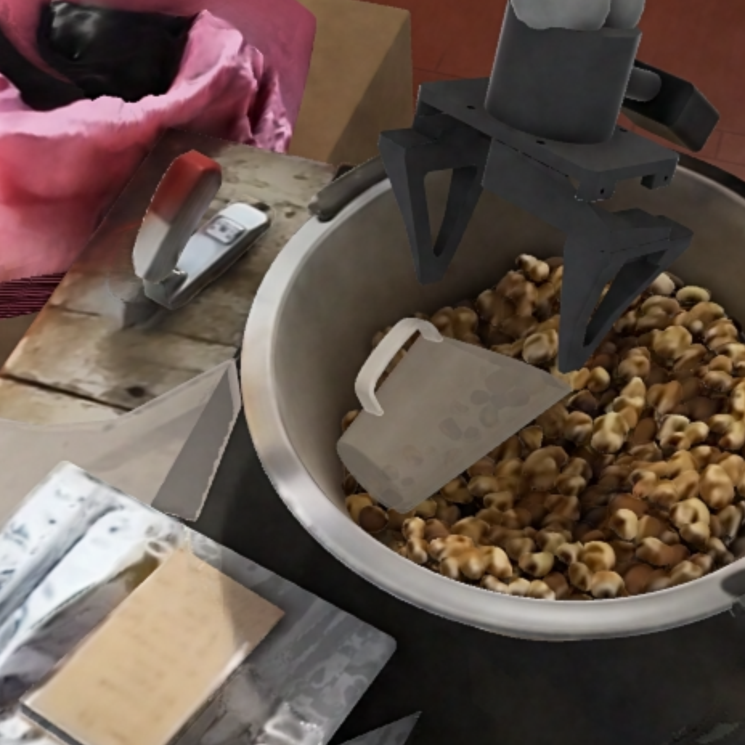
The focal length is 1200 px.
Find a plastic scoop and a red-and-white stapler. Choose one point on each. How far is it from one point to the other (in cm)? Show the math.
Plastic scoop: at (458, 384), depth ≈ 58.2 cm
Red-and-white stapler: at (187, 267), depth ≈ 78.4 cm
Difference across the image ≈ 19.2 cm
Depth difference = 78.4 − 58.2 = 20.2 cm
Distance = √(difference across the image² + depth difference²) = √(19.2² + 20.2²) = 27.9 cm
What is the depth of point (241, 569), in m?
0.638
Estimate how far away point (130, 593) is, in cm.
63.0
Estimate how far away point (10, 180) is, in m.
0.784
